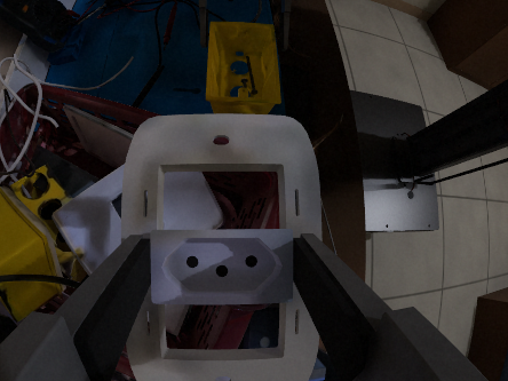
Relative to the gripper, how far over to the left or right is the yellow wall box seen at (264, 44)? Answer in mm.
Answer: right: 53mm
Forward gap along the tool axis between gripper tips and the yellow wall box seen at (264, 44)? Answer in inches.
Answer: ~9.4in
